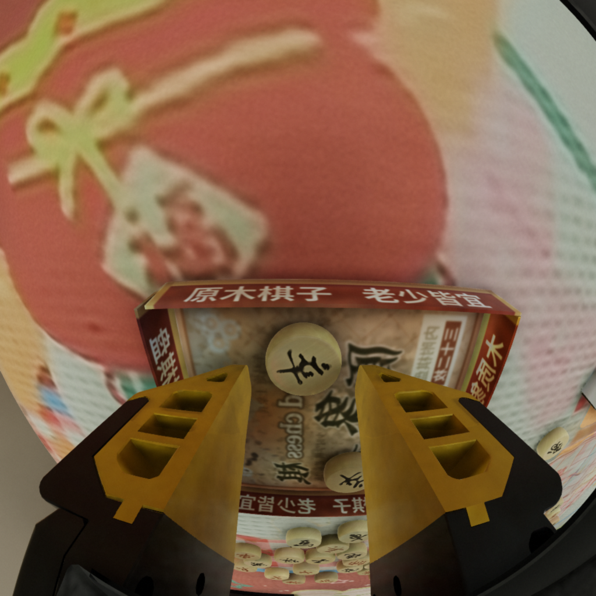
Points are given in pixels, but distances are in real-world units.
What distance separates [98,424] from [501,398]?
0.22 meters

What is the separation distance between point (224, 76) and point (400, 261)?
0.09 meters

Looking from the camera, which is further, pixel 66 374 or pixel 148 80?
pixel 66 374

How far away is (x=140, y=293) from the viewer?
10.1 cm

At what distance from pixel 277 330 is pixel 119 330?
0.07 m

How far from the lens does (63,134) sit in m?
0.08

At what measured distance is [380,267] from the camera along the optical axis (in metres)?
0.10

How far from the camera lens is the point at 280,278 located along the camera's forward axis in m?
0.10

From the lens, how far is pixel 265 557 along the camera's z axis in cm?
19.0

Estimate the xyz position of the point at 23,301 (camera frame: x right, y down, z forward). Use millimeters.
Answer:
(-141, 2, 104)

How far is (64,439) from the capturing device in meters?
0.14

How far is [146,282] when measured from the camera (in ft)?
0.33

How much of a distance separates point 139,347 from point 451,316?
12.6cm

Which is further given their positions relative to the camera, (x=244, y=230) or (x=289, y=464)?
(x=289, y=464)

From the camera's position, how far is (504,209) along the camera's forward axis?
0.09m

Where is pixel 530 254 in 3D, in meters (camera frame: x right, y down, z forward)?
(0.094, -0.018, 0.092)

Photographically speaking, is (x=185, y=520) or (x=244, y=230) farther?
(x=244, y=230)
